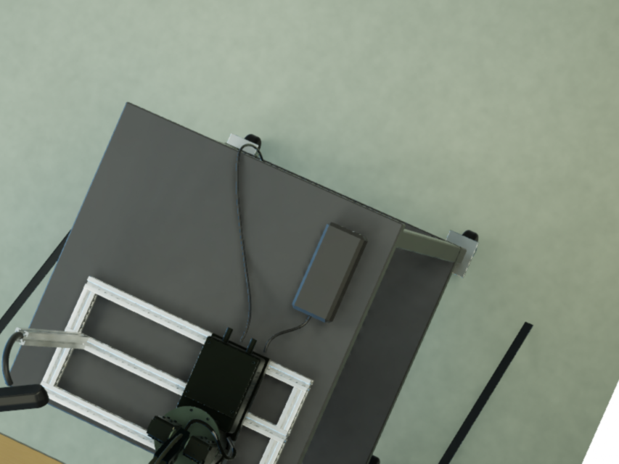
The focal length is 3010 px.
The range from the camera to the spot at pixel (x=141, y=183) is 455cm.
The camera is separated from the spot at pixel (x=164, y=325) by 451cm.
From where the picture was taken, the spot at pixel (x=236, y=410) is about 441cm away.
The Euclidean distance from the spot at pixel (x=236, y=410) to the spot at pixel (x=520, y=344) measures 84cm.
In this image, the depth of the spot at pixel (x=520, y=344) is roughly 510cm.
